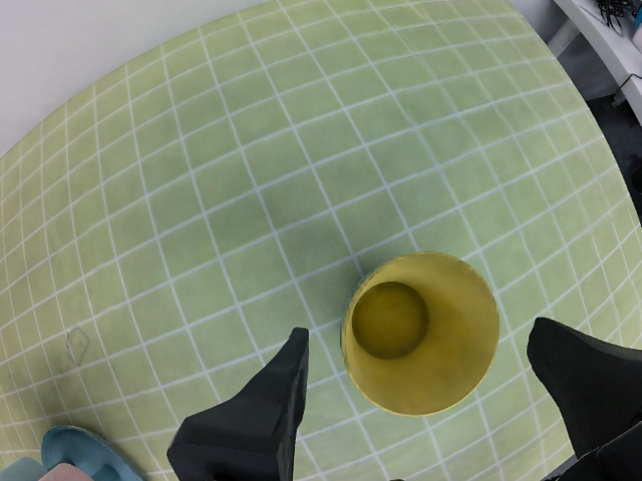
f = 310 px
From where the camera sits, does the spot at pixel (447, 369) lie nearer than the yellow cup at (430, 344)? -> Yes.
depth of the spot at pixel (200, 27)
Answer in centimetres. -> 27.5 cm.
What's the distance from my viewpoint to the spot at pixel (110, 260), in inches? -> 9.2 in.
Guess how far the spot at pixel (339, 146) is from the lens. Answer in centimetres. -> 24.7 cm.
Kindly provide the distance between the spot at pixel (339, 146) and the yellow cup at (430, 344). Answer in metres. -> 0.168 m.
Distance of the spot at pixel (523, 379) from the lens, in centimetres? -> 21.3 cm.
